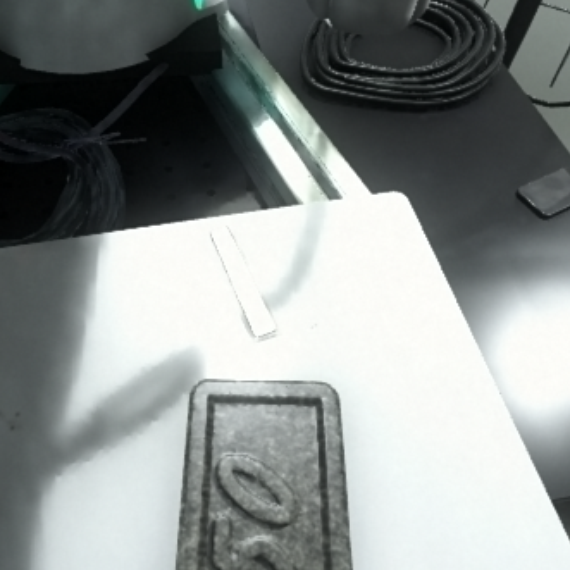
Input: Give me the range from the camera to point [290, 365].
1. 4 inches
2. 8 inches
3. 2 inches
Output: 2
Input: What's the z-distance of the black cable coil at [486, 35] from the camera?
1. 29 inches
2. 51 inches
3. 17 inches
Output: 3
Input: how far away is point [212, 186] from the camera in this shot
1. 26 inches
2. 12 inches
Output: 2
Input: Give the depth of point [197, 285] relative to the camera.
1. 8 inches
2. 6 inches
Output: 1
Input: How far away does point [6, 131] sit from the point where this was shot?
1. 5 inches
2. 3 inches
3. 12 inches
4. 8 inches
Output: 3
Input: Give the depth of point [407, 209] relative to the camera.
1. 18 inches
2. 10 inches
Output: 2
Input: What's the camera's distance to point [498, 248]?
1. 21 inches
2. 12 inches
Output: 2
